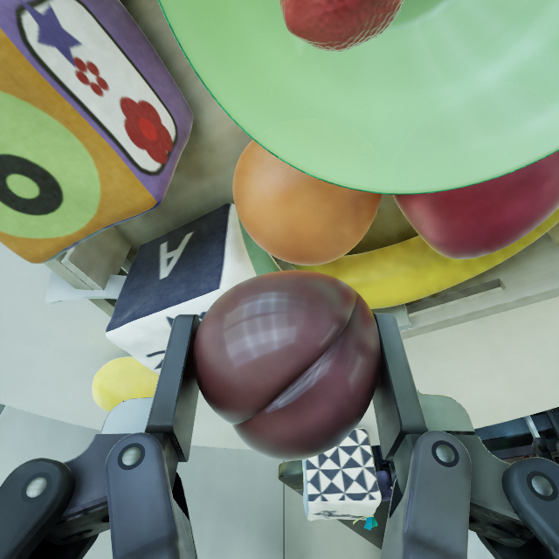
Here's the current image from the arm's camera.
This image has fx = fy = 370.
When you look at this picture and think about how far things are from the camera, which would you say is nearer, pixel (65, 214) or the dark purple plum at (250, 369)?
The dark purple plum at (250, 369).
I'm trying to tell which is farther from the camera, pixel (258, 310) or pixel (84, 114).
Pixel (84, 114).
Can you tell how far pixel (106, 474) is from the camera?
~8.0 cm.
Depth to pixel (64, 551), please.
~8.9 cm.
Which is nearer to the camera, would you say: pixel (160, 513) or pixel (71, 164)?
Pixel (160, 513).
